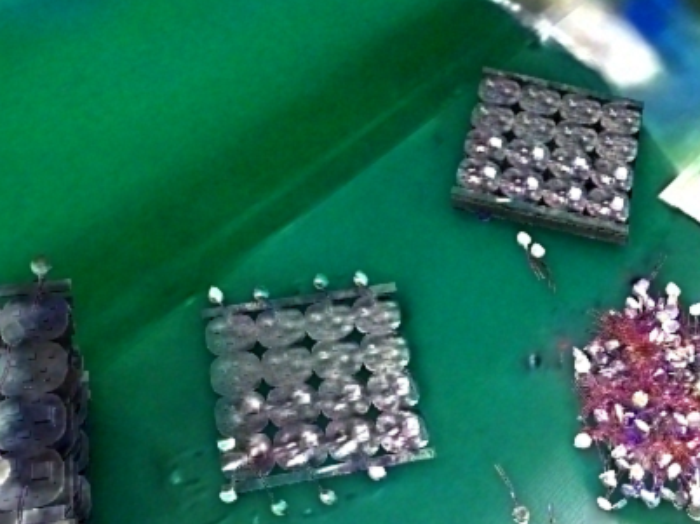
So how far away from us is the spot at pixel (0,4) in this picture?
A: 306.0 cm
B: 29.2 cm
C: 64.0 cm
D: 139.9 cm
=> C
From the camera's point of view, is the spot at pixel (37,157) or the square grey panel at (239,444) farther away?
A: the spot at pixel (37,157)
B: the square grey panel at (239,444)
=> A
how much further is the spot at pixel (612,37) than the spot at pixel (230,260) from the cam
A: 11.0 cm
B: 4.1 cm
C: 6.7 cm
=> A
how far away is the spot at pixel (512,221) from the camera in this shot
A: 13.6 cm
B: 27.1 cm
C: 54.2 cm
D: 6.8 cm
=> C
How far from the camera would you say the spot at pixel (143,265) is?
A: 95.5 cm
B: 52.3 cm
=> B
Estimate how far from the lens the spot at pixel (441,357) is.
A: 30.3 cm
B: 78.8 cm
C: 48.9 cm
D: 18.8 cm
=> C
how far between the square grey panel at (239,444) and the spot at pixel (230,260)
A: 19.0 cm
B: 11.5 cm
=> B
